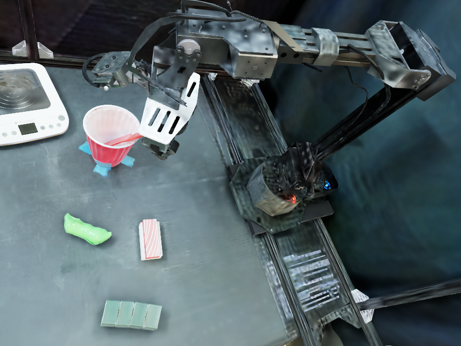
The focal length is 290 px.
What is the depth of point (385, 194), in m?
0.67
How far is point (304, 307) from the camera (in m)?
0.67
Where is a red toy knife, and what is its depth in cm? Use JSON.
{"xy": [125, 139], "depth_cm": 57.7}
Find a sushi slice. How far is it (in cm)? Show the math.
Location: (141, 307)
Opposite edges: (135, 328), (141, 302)
Size in the image = √((141 − 135)² + (328 − 302)²) = 27 px
Real size ≈ 4.4 cm
Depth = focal length × real size ÷ size in the image = 290 × 4.4 ÷ 27 = 47.3 cm
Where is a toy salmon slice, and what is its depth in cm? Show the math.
Location: (153, 247)
Opposite edges: (148, 219), (153, 258)
Size in the image = √((153 − 148)² + (258 − 219)²) = 39 px
Real size ≈ 7.7 cm
Depth = focal length × real size ÷ size in the image = 290 × 7.7 ÷ 39 = 57.3 cm
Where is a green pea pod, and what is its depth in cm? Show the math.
Location: (73, 226)
Opposite edges: (64, 221), (105, 239)
Size in the image = √((105 − 64)² + (239 − 221)²) = 45 px
Real size ≈ 7.7 cm
Depth = focal length × real size ÷ size in the image = 290 × 7.7 ÷ 45 = 49.6 cm
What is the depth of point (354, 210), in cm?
78.1
